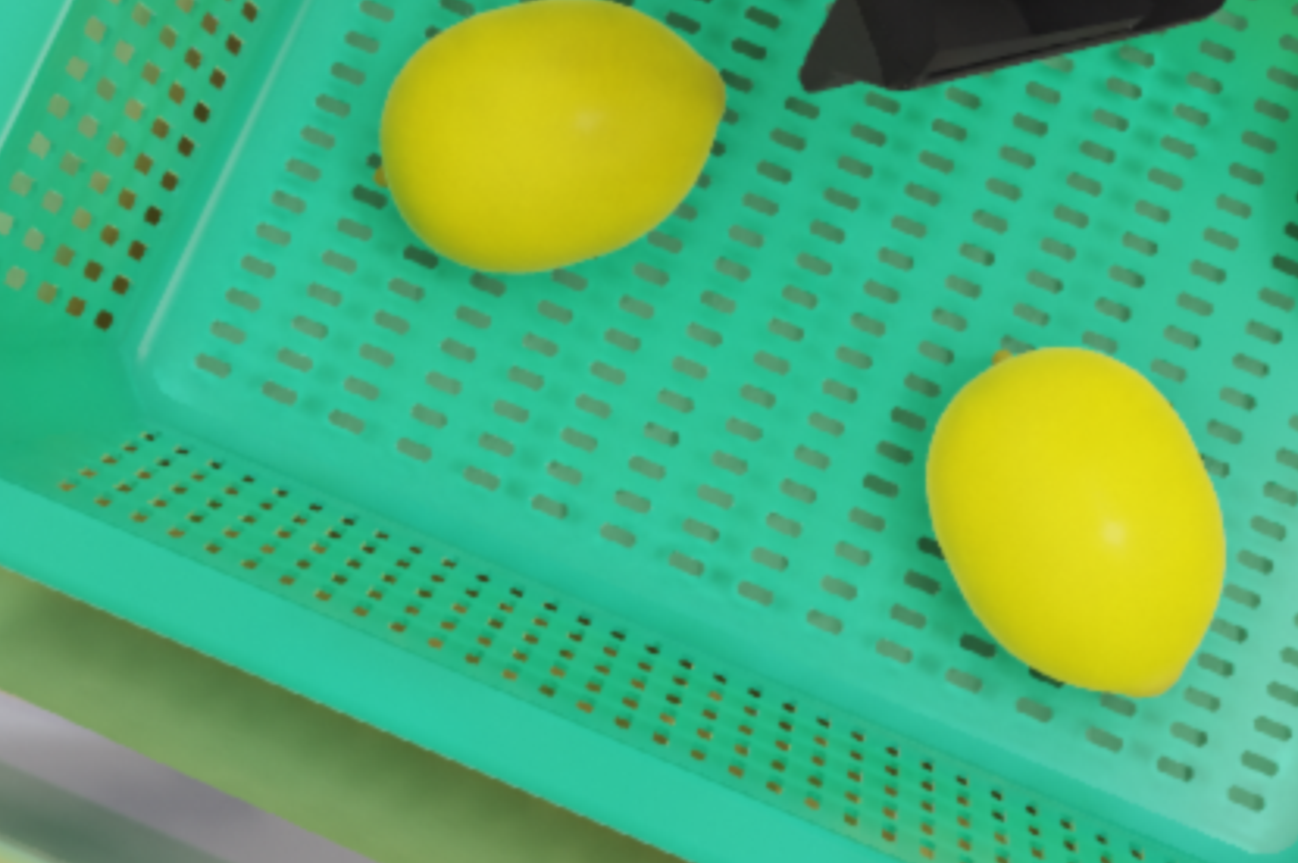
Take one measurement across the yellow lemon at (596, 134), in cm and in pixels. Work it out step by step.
True span ≈ 7.1 cm
Edges: (378, 134), (715, 134)
Span in pixels = 715 - 378 = 337 px
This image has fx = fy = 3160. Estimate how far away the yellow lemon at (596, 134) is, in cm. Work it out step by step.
Distance = focal length × true span / span in pixels = 3160 × 7.1 / 337 = 66.6 cm
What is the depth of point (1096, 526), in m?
0.627
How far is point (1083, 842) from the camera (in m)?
0.638
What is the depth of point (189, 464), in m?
0.656
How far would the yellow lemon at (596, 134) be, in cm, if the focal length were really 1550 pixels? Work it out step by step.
Distance = focal length × true span / span in pixels = 1550 × 7.1 / 337 = 32.7 cm
